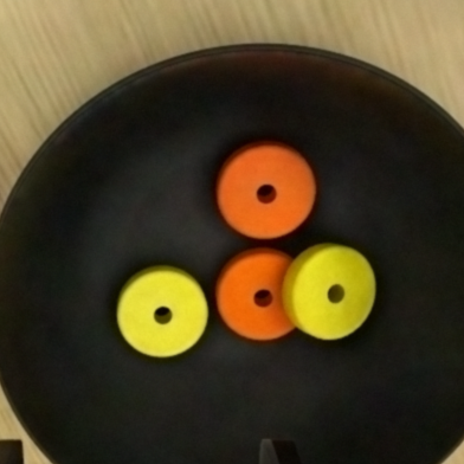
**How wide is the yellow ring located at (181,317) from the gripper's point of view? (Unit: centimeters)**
From the image, the width of the yellow ring located at (181,317) is estimated at 3.6 centimetres.

